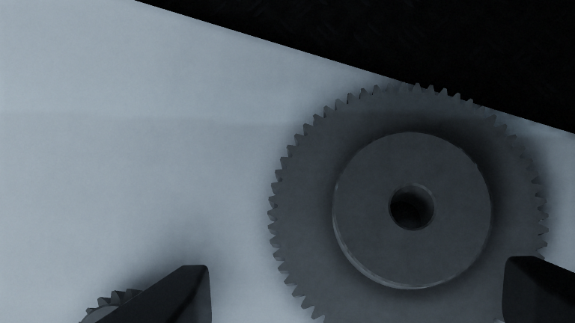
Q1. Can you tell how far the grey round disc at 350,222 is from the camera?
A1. roughly 6 inches

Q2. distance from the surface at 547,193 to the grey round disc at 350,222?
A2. roughly 2 inches

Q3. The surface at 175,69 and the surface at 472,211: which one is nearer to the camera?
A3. the surface at 472,211

